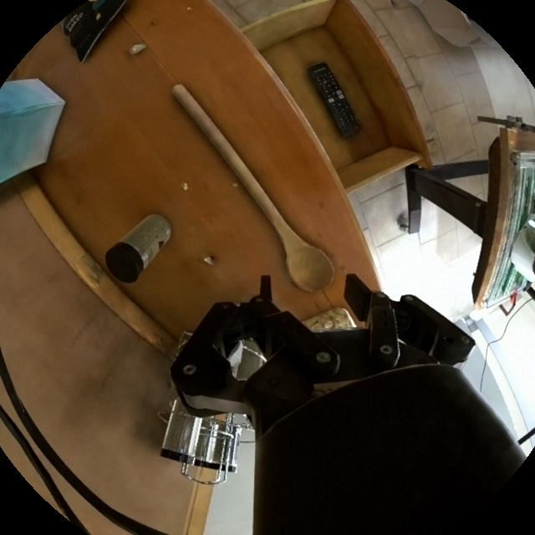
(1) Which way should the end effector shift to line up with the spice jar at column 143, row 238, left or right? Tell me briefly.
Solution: The spice jar at column 143, row 238? left.
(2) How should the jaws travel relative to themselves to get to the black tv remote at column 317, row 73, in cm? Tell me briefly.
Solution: About 6.6 cm right, 32.1 cm up and 27.0 cm forward.
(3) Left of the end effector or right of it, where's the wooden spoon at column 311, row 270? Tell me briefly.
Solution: The wooden spoon? right.
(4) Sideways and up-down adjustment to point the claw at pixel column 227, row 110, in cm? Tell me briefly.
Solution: Correction is 7.3 cm left and 15.8 cm up.
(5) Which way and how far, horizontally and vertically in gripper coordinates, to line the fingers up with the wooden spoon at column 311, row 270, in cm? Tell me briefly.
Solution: It's 2.5 cm right and 3.3 cm down.
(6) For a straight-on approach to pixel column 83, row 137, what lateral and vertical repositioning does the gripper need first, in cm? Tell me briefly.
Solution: 28.2 cm left and 17.0 cm up, then it's aligned.
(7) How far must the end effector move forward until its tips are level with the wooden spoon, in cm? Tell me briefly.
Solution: Around 10.9 cm to go.
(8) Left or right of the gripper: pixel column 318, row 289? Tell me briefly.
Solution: Right, that's it.
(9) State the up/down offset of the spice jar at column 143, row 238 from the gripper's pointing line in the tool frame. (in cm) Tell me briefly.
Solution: Jog 2.6 cm up.
